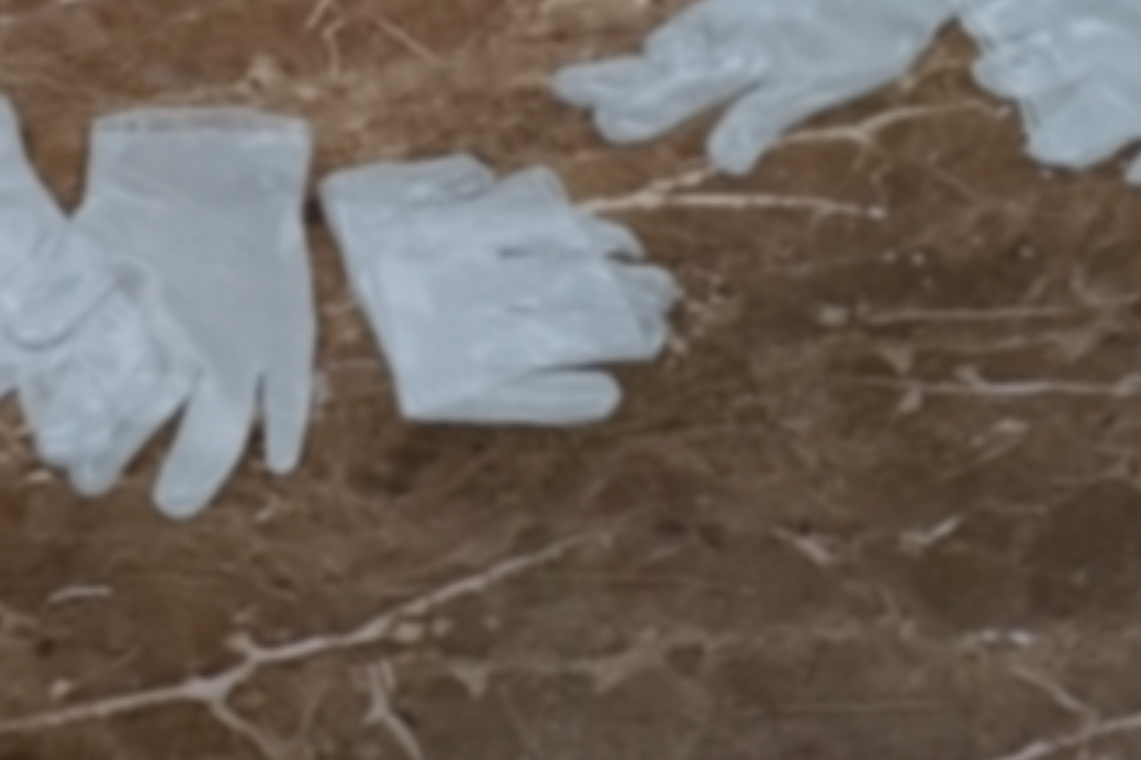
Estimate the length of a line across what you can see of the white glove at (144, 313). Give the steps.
Real size ≈ 13.0 cm
Edges: (14, 313), (314, 313)
Apparent size = 314 − 14 = 300 px
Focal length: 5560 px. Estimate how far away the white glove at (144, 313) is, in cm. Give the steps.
Distance from the camera = focal length × real size ÷ apparent size = 5560 × 13.0 ÷ 300 = 240.9 cm
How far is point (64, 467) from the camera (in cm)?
233.5
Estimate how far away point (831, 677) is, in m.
2.248
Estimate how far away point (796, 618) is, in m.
2.271
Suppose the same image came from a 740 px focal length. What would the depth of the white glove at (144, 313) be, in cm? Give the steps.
Distance from the camera = focal length × real size ÷ apparent size = 740 × 13.0 ÷ 300 = 32.1 cm
